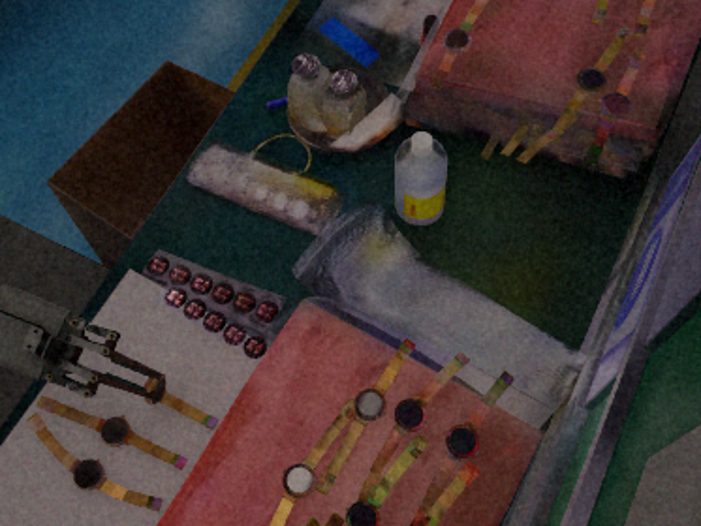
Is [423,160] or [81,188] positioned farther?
[81,188]

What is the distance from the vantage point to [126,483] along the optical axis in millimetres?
963

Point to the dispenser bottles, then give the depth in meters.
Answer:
(318, 106), 1.131 meters

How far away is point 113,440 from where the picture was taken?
3.204 ft

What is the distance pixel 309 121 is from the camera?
1.175 meters

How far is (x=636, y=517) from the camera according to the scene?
1.802ft

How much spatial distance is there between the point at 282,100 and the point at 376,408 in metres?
0.533

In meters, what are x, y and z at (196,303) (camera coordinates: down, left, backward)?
(0.056, 0.215, -1.069)

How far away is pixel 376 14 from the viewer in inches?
51.35

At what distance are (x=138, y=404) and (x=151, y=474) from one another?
0.094 metres

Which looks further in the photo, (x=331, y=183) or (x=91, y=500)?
(x=331, y=183)

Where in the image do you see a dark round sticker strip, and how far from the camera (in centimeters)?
[220,324], 105.6 centimeters

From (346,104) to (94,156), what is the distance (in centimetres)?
59.2

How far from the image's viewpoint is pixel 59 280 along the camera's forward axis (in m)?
1.509

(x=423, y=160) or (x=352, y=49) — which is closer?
(x=423, y=160)

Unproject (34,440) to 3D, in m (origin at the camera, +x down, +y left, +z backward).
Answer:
(0.230, 0.410, -0.987)

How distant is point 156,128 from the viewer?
1583mm

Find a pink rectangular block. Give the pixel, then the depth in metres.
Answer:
(294, 414), 0.939 metres

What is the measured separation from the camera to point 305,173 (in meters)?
1.155

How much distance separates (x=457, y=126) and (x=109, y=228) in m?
0.631
